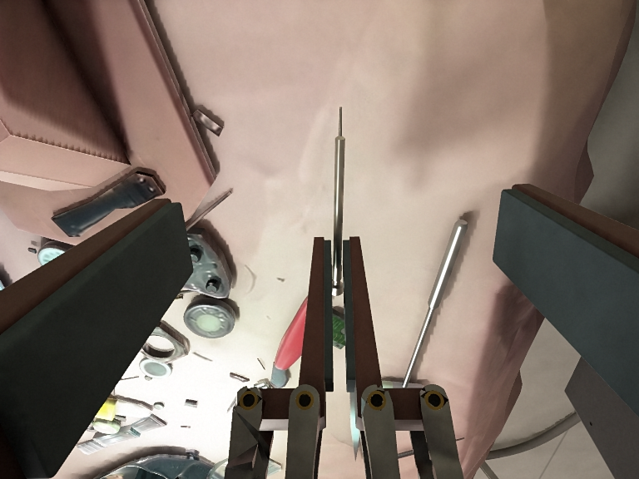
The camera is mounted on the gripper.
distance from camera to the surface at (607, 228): 6.7 centimetres
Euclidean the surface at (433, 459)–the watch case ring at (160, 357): 21.7 centimetres
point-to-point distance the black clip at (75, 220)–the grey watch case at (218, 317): 9.9 centimetres
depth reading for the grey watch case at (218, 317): 25.3 centimetres
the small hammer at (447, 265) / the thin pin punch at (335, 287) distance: 7.6 centimetres
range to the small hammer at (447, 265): 22.6 centimetres
